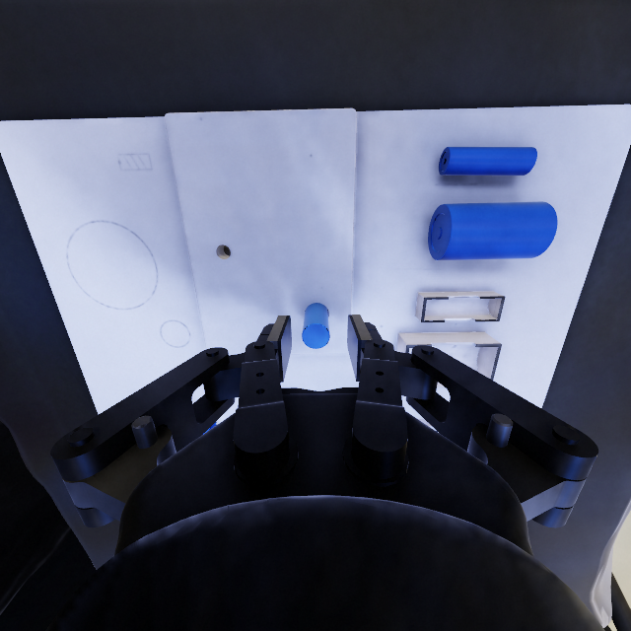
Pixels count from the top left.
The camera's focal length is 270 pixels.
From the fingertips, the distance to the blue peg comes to 0.016 m.
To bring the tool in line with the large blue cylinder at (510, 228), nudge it right.
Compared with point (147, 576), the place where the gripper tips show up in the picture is higher.
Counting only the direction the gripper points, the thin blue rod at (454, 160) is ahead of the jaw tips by 0.032 m.
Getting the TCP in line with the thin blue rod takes 0.076 m right and 0.094 m up.
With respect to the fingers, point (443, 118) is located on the right.
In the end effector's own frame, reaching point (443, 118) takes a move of 0.072 m right, 0.117 m up and 0.047 m forward.
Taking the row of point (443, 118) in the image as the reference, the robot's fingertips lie below it.
